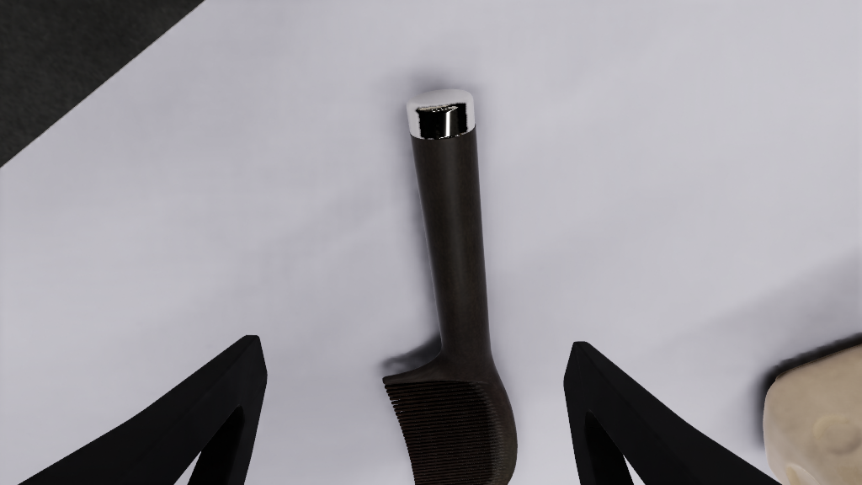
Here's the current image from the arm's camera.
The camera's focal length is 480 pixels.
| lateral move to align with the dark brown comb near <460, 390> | Right 1.6 cm |
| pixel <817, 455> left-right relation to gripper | Right |
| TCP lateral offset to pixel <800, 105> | Right 12.7 cm |
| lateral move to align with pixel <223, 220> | Left 6.5 cm |
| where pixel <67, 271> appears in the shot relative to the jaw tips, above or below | Above |
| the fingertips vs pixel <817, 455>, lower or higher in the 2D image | Higher |
